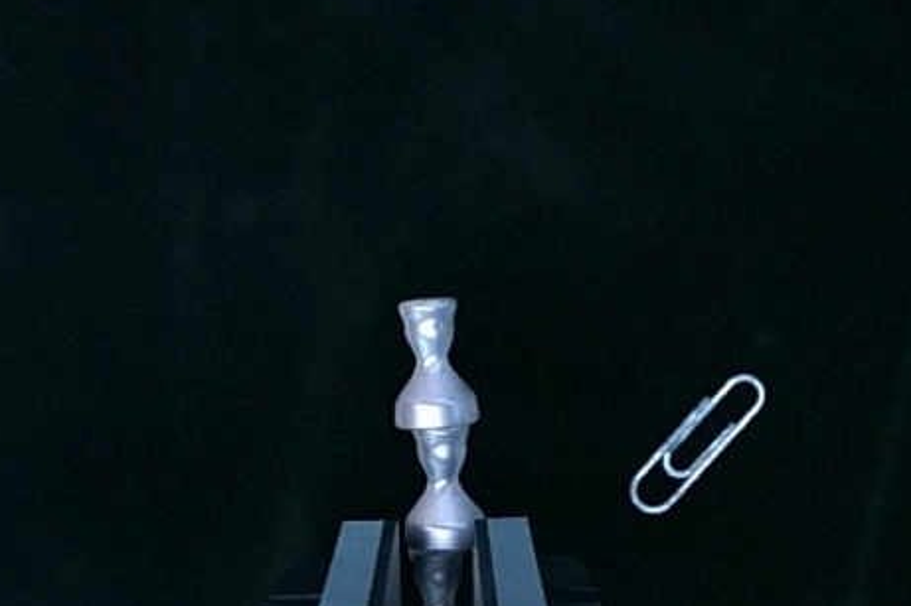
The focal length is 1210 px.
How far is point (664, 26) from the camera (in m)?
0.18
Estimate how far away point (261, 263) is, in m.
0.18
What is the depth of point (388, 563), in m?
0.14
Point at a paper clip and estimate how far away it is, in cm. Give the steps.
Pixel: (710, 456)
Endpoints: (637, 507), (756, 377)
Size in pixels = sqrt((756 - 637)**2 + (507 - 377)**2) = 176 px
Real size ~ 2.7 cm
Distance = focal length * real size / size in pixels = 1210 * 2.7 / 176 = 18.6 cm
